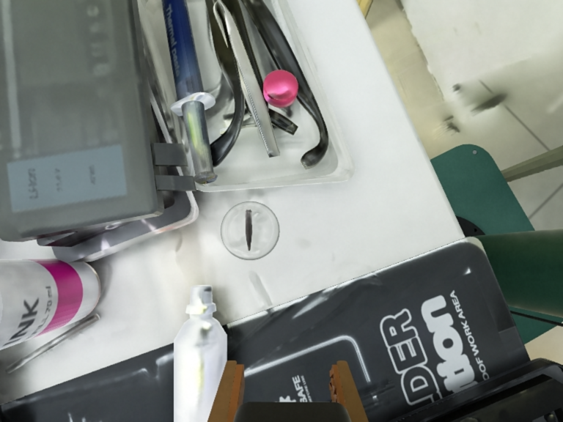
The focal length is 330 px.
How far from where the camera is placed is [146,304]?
20.6 centimetres

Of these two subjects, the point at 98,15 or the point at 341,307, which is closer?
the point at 98,15

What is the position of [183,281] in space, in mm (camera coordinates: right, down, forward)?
(-62, 45, 209)

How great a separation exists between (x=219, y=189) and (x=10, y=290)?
0.346 feet

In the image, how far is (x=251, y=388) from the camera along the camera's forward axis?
0.20m

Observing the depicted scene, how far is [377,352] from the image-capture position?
20.5cm

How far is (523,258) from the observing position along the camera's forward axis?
0.48 meters

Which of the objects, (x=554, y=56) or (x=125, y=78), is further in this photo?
(x=554, y=56)

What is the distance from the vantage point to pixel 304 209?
217mm

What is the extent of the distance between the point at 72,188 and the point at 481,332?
0.25m

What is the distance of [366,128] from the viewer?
226 millimetres

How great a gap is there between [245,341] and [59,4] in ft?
0.69

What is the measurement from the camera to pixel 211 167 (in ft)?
0.65

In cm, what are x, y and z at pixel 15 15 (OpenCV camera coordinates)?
(-13.6, -10.0, 16.7)

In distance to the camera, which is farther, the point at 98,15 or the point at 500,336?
the point at 500,336

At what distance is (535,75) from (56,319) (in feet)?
4.97

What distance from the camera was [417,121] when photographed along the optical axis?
111.9 centimetres
